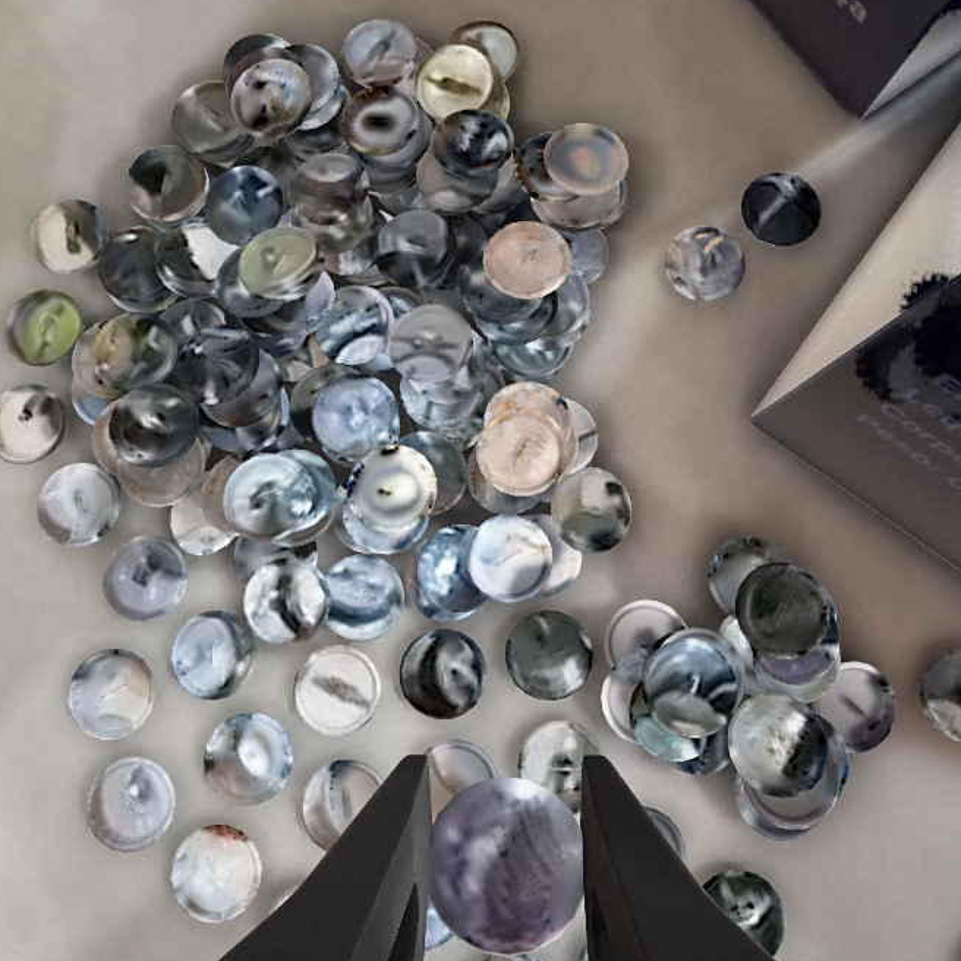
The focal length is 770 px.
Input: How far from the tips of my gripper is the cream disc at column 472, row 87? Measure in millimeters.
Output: 168 mm
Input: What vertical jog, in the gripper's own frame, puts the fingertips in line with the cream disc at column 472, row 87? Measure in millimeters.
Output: 96 mm up
